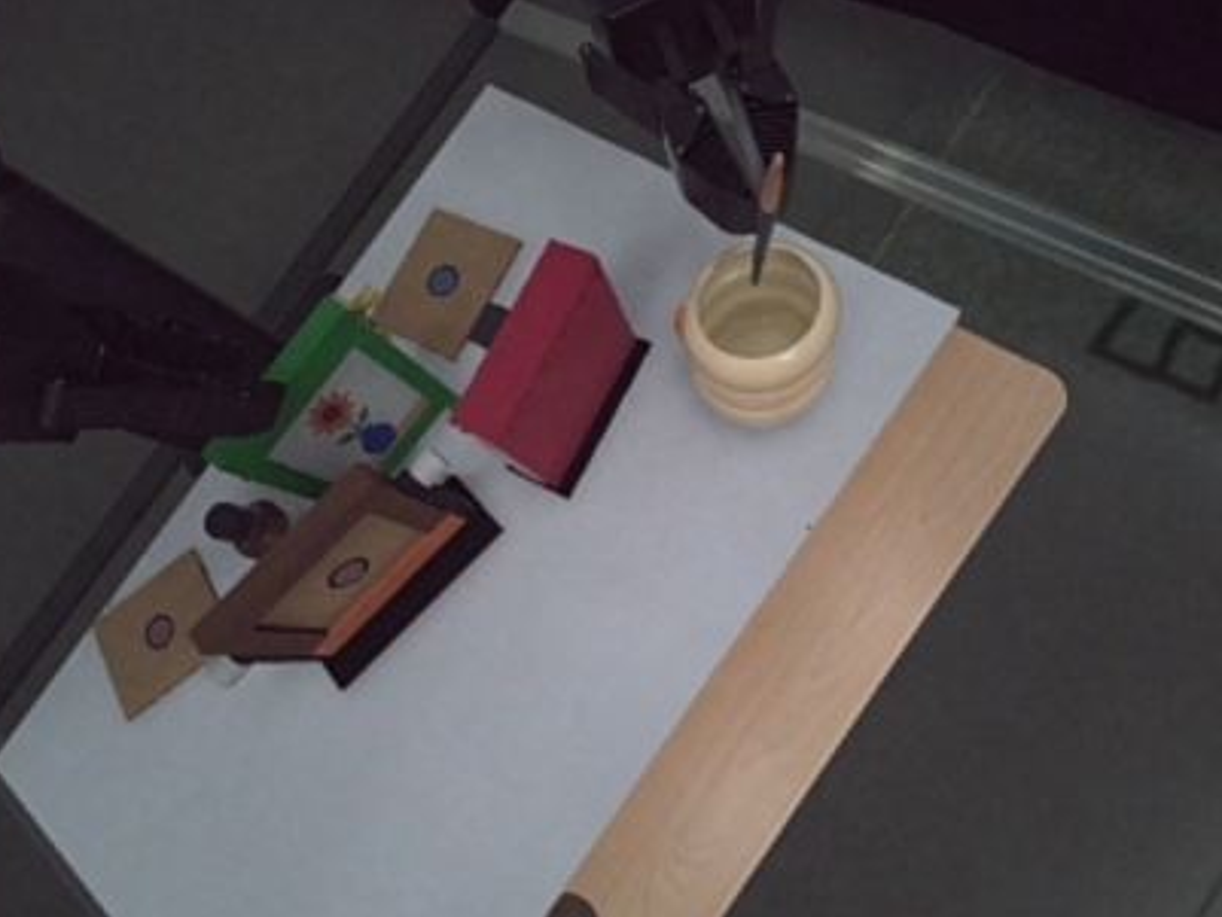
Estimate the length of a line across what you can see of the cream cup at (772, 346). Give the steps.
Physical size ≈ 12.2 cm
Edge pixels: (725, 251), (804, 409)
Size in the image = √((804 − 725)² + (409 − 251)²) = 177 px
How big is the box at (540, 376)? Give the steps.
Physical size ≈ 14.4 cm
Edge pixels: (498, 456), (600, 265)
Size in the image = √((600 − 498)² + (456 − 265)²) = 217 px
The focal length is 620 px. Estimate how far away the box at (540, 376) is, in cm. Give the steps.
Distance from the camera = focal length × physical size ÷ size in the image = 620 × 14.4 ÷ 217 = 41.1 cm
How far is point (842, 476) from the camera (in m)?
0.46
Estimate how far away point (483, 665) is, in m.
0.49
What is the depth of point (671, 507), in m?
0.48
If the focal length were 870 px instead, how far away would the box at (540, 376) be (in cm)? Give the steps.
Distance from the camera = focal length × physical size ÷ size in the image = 870 × 14.4 ÷ 217 = 57.7 cm
